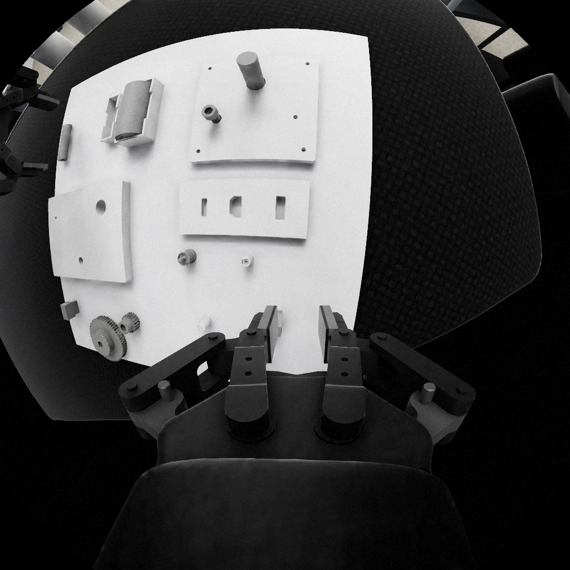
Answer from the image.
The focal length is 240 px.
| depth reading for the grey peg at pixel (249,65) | 11.5 centimeters |
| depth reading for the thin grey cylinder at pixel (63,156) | 16.7 centimeters |
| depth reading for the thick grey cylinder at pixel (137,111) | 14.3 centimeters |
